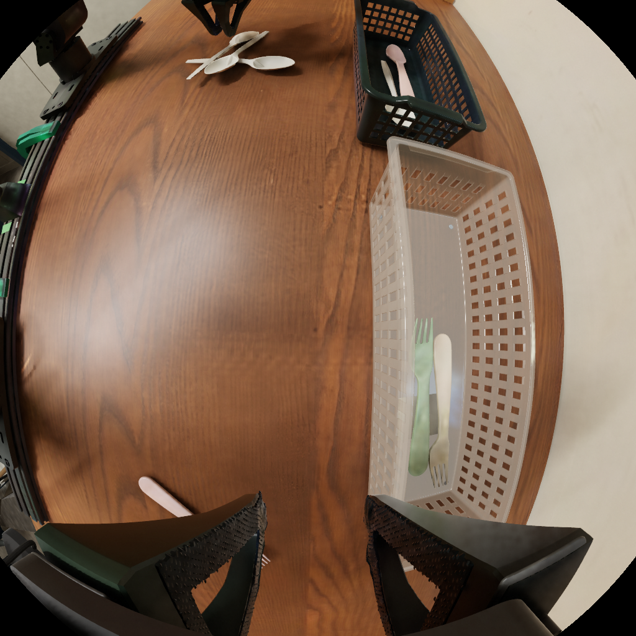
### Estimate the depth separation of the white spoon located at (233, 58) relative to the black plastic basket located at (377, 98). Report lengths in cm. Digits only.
6.3

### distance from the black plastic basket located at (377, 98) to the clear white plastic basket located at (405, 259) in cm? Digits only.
14.7

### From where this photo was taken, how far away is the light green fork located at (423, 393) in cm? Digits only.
23.3

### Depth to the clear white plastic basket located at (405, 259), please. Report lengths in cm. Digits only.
15.5

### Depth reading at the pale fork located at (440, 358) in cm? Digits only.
24.0

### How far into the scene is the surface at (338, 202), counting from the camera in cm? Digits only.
25.0

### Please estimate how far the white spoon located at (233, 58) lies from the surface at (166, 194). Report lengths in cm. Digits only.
22.1

